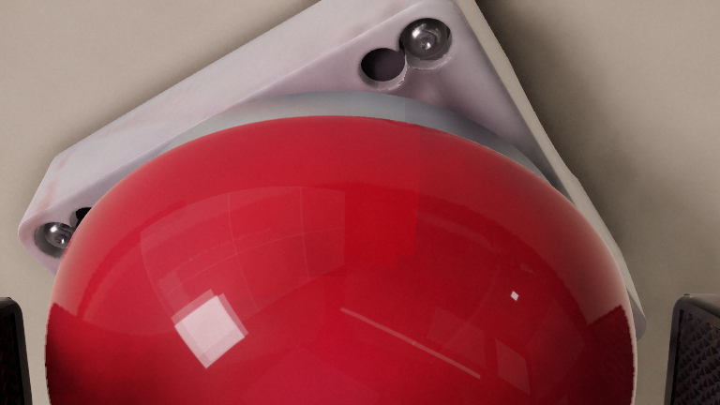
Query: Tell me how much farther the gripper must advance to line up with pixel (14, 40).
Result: roughly 27mm
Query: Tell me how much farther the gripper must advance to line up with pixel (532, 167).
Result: roughly 8mm
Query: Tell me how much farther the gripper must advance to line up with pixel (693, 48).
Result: roughly 28mm
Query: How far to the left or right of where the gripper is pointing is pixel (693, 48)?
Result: right 59mm
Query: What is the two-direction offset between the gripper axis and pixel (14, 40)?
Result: left 57mm, then up 47mm
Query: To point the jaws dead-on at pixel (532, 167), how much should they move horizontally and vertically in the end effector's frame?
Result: right 29mm, then up 30mm
